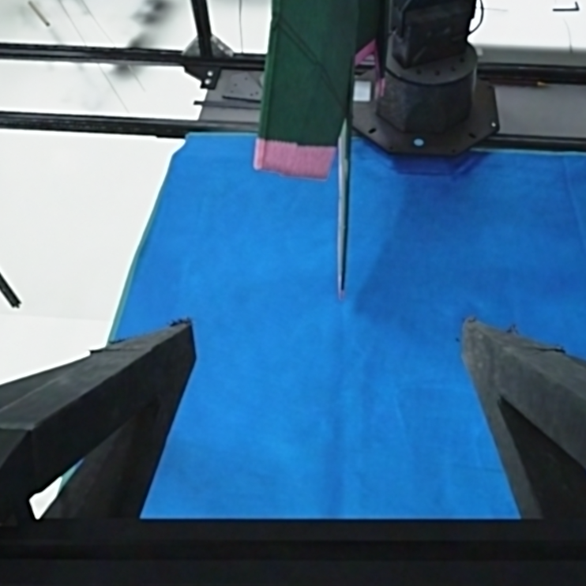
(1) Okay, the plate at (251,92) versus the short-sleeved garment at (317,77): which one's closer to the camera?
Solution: short-sleeved garment
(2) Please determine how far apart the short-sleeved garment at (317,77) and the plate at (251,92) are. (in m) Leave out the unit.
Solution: 0.639
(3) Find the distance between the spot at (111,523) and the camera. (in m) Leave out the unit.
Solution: 0.085
